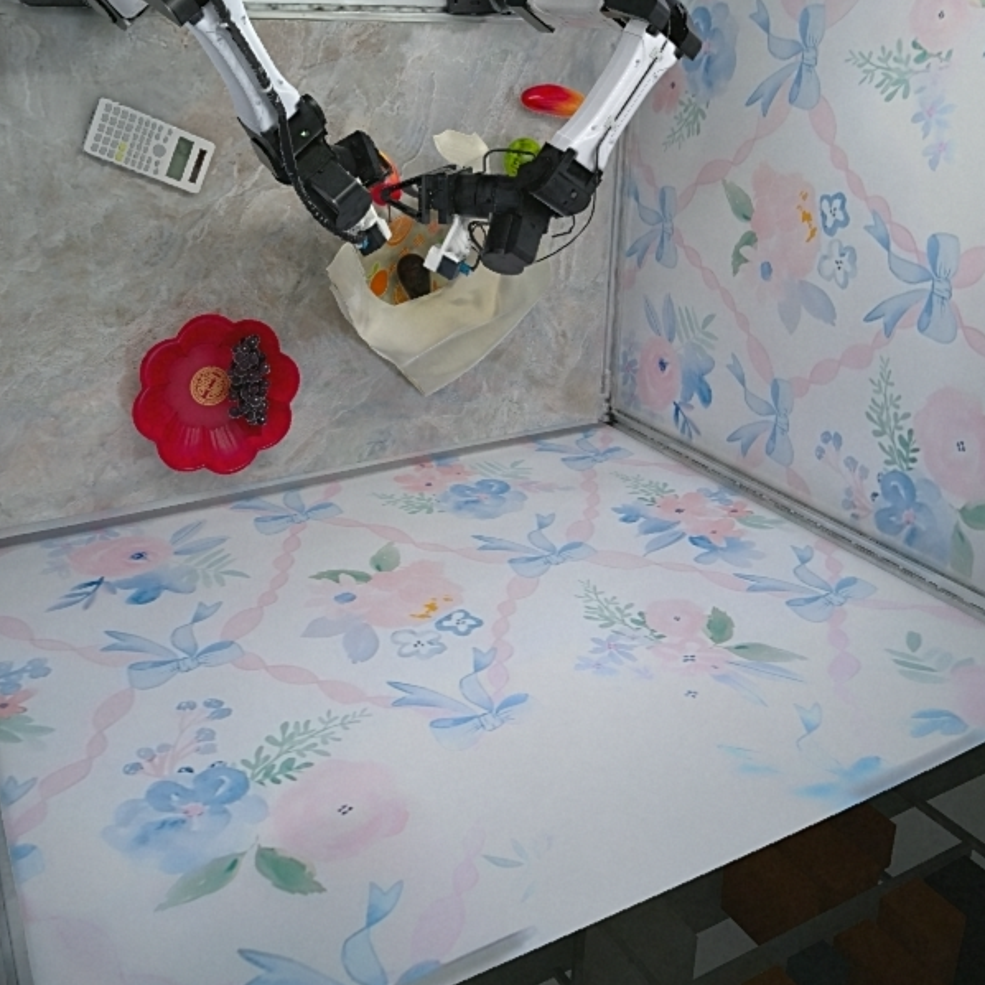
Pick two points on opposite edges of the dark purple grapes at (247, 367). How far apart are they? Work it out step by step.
Physical size ≈ 13.0 cm
Opposite edges: (247, 337), (247, 421)
Apparent size = 421 − 337 = 84 px
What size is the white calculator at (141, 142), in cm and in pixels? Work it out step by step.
Physical size ≈ 16.7 cm
Opposite edges: (89, 122), (207, 168)
Apparent size = √((207 − 89)² + (168 − 122)²) = 127 px
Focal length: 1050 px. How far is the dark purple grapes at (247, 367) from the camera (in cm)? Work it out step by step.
Distance from the camera = focal length × physical size ÷ apparent size = 1050 × 13.0 ÷ 84 = 162.5 cm
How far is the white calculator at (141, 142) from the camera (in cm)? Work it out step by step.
Distance from the camera = focal length × physical size ÷ apparent size = 1050 × 16.7 ÷ 127 = 138.1 cm
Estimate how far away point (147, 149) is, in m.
1.439
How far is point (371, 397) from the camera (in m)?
1.751
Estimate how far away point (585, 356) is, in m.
1.944
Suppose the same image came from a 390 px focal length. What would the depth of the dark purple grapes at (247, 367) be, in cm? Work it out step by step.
Distance from the camera = focal length × physical size ÷ apparent size = 390 × 13.0 ÷ 84 = 60.4 cm
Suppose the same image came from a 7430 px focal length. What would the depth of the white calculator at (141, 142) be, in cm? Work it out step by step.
Distance from the camera = focal length × physical size ÷ apparent size = 7430 × 16.7 ÷ 127 = 977.0 cm
